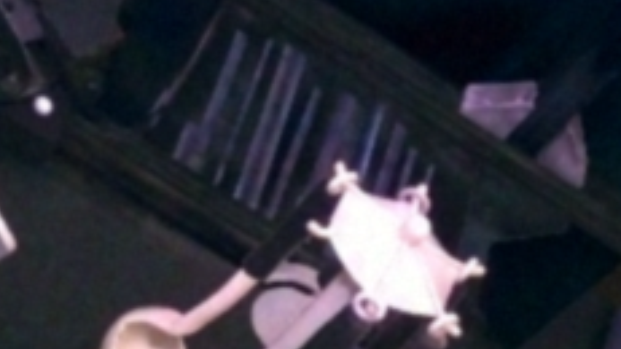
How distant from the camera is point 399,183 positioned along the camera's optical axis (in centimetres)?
180.4

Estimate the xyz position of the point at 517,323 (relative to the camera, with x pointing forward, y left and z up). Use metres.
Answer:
(1.990, -0.112, -0.081)

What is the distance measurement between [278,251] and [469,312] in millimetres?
302

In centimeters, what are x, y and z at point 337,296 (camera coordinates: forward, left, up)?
(146.1, -1.1, -4.9)

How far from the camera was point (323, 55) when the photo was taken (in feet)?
5.992

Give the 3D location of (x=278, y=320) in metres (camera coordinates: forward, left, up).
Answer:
(1.537, 0.014, -0.062)

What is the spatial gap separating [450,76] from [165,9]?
17.7cm

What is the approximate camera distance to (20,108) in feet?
5.328

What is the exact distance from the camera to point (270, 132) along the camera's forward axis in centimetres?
177.0

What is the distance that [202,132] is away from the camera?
1.742m

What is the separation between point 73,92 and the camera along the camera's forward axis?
128.1cm

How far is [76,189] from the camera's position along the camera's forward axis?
1.667 m

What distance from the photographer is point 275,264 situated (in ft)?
4.884

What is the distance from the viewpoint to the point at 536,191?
1.855 metres
